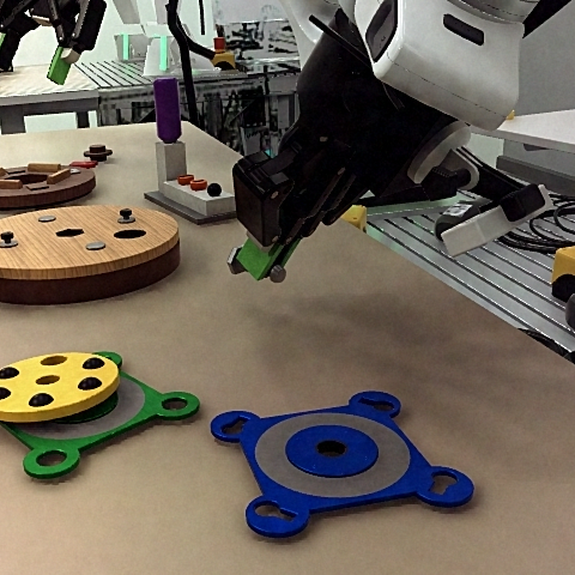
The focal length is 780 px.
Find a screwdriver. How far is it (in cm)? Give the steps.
Position in the image: (165, 97)
Edge pixels: (165, 78), (170, 143)
Apparent size = sqrt((170 - 165)^2 + (143 - 78)^2) = 65 px
Real size: about 6.6 cm
Distance = focal length * real size / apparent size = 780 * 6.6 / 65 = 79.2 cm
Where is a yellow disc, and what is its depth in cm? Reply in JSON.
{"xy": [14, 391], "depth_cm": 40.3}
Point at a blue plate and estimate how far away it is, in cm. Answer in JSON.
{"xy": [292, 488], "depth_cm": 33.0}
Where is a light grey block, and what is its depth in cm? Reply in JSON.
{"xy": [204, 209], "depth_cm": 73.9}
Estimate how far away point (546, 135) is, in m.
1.616
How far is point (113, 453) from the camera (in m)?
0.371
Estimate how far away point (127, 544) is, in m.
0.309
